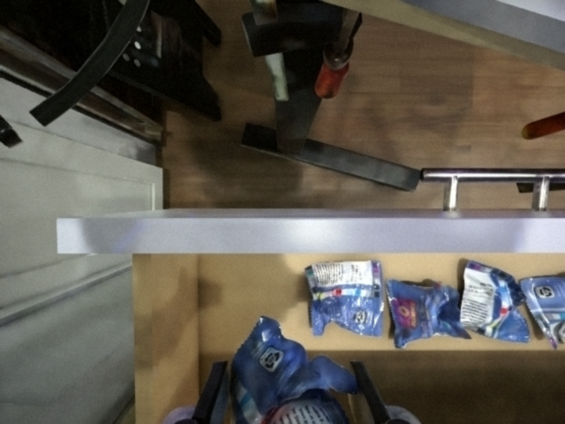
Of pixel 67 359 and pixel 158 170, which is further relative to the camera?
pixel 158 170

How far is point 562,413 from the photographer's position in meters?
0.27

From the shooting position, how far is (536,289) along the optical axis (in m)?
0.26

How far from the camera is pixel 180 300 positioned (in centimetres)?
21.6

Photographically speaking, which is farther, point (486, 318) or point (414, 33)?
point (414, 33)

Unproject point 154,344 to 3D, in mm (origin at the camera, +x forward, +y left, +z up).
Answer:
(172, 85, -89)

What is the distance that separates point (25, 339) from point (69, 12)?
60.2cm

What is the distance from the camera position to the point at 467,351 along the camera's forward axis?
0.871 feet

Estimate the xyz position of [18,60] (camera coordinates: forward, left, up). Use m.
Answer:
(0.414, 0.425, 0.243)

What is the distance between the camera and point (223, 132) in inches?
39.88

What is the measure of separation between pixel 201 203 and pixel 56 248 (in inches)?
22.37

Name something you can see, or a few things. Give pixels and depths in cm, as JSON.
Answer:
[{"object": "crumpled sachet", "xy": [265, 368], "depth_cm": 11.7}, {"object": "blue white sachet", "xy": [485, 305], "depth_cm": 24.5}]

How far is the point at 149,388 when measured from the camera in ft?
0.56

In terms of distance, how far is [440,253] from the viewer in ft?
0.86

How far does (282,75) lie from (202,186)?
826 mm

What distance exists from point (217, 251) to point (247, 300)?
143 millimetres

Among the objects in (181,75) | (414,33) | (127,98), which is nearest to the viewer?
(127,98)

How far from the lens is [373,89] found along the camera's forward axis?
3.314 ft
